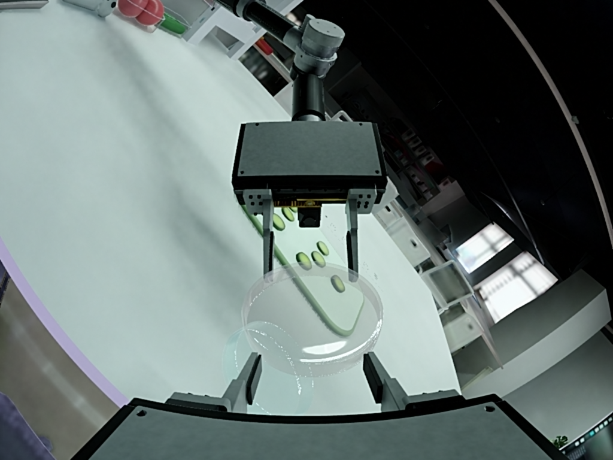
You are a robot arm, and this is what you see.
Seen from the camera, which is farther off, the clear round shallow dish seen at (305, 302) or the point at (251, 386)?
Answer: clear round shallow dish seen at (305, 302)
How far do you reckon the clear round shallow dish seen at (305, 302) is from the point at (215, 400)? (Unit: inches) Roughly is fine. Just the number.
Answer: 5
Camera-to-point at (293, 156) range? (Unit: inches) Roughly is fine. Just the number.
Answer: 12
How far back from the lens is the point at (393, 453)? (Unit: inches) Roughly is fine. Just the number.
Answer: 3
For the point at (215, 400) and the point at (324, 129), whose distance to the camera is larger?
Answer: point at (324, 129)
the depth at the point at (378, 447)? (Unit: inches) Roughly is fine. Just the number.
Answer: 3
